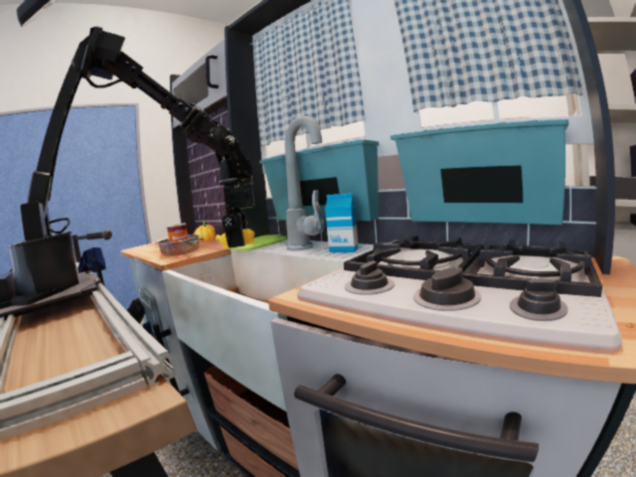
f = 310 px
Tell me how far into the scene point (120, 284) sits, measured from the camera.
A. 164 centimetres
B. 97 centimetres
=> A. 164 centimetres
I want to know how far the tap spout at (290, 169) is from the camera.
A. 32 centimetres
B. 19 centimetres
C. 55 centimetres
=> C. 55 centimetres
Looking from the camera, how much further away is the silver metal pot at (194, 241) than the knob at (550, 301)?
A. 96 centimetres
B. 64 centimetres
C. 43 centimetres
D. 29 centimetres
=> C. 43 centimetres
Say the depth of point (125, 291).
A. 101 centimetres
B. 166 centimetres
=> B. 166 centimetres
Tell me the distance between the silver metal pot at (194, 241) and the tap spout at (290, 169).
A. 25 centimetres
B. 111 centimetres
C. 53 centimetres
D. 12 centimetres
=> A. 25 centimetres
